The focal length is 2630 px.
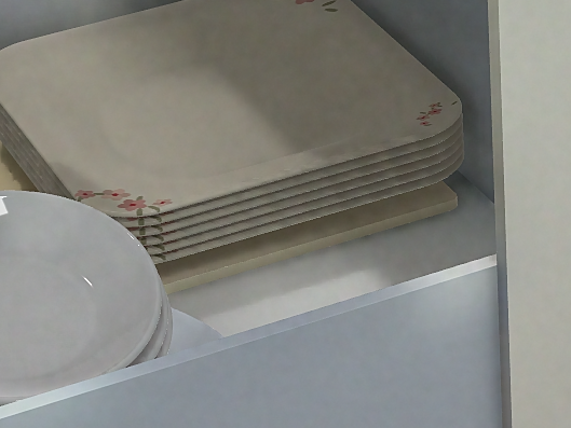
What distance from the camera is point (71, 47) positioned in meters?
1.645

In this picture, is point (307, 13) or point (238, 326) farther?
point (307, 13)

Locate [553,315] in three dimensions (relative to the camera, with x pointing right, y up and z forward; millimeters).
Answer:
(125, -47, 1228)

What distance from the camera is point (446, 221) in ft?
5.078

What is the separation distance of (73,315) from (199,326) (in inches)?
3.83

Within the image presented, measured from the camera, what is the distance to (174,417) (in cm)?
117.4

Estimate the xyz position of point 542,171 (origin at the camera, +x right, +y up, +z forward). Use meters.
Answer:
(0.116, 0.019, 1.186)

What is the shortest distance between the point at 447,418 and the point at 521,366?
0.044 meters

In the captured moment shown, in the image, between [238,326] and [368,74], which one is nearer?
[238,326]

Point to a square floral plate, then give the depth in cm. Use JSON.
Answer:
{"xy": [284, 50], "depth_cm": 165.0}

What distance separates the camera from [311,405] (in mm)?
1204

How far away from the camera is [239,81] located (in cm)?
162.7

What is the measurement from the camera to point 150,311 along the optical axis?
4.327 feet

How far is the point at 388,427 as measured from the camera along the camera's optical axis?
123.0 cm

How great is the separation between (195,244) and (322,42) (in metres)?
0.210

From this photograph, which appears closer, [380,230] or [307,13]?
[380,230]

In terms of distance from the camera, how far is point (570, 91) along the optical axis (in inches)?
46.16

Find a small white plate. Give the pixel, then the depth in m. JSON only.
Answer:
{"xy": [99, 294], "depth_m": 1.345}

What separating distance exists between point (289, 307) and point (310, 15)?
0.842ft
